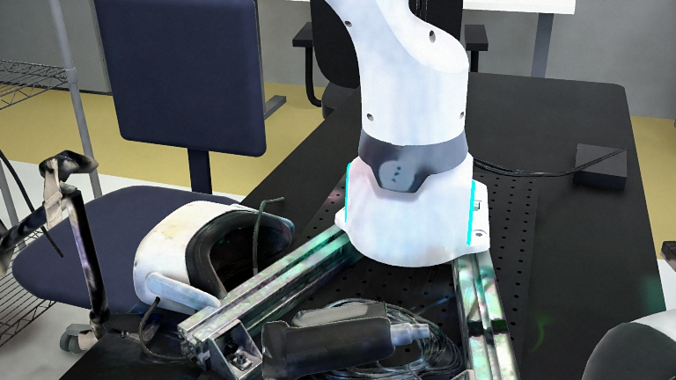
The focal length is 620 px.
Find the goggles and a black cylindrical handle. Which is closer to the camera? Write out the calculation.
Goggles: pixel (183, 263), depth: about 67.4 cm
Black cylindrical handle: pixel (313, 352), depth: about 57.9 cm
Compare the depths: 57.9 < 67.4
Answer: black cylindrical handle
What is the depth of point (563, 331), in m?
0.68
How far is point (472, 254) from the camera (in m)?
0.74
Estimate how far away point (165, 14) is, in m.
1.43
